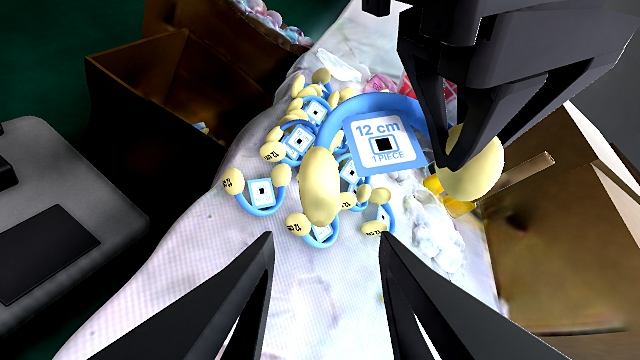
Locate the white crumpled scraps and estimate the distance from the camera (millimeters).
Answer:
(439, 246), 634 millimeters

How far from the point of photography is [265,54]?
1.029 metres

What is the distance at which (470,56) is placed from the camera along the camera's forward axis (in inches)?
3.46

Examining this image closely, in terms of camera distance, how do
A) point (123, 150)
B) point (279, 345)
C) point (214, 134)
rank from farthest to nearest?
point (214, 134)
point (123, 150)
point (279, 345)

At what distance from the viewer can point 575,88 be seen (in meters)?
0.115

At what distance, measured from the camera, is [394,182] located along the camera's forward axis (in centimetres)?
70.4

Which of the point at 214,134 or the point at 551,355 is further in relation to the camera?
the point at 214,134

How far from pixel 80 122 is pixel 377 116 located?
127.1 centimetres

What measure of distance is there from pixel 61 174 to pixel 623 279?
1316 millimetres

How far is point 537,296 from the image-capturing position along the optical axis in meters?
0.635

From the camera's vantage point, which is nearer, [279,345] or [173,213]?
[279,345]

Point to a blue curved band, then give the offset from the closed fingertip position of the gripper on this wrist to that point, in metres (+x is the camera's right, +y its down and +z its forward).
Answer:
(386, 149), offset (0.037, -0.044, 0.052)

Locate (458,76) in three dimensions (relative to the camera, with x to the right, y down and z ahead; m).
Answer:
(0.046, -0.035, 0.095)

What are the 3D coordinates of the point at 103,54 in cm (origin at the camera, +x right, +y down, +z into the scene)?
(-54.3, -31.5, 70.8)

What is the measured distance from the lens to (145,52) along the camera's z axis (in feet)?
2.745

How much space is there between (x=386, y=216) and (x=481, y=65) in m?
0.527

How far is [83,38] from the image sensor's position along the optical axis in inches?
47.78

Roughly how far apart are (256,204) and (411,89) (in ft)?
1.811

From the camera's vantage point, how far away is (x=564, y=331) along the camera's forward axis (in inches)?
22.28
